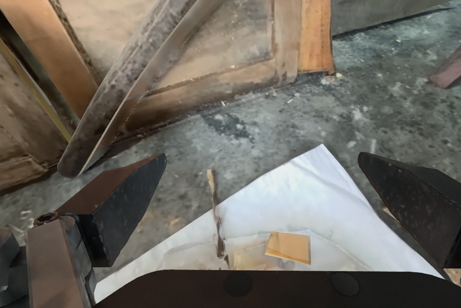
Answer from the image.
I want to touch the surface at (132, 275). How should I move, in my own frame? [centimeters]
Left by 15cm, then down by 21cm, then forward by 8cm
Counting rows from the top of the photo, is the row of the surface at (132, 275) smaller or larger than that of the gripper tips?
Larger
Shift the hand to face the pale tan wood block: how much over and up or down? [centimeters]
Right by 3cm, then down by 15cm
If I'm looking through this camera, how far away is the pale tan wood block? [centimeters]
27cm
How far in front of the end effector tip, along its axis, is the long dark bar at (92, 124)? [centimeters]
17cm
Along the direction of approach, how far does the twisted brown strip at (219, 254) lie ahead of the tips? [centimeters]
8cm
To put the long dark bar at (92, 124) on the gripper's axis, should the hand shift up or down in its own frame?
Down
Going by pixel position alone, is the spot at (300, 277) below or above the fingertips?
Below
